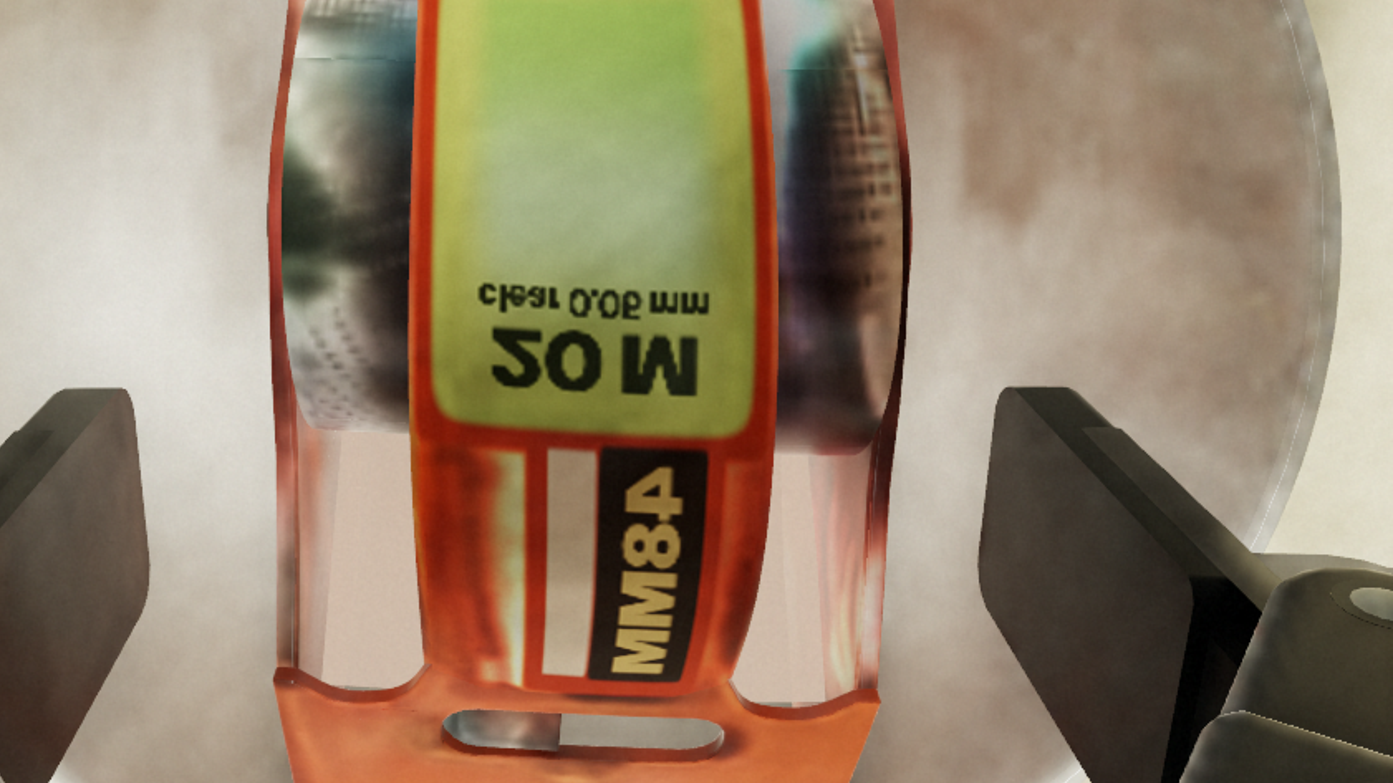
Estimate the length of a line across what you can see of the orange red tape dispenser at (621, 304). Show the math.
Real span ~ 5.2 cm
Edges: (268, 295), (907, 312)
Span in pixels = sqrt((907 - 268)**2 + (312 - 295)**2) = 639 px
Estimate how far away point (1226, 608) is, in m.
0.083
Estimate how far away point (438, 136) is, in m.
0.100
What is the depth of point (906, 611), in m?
0.160
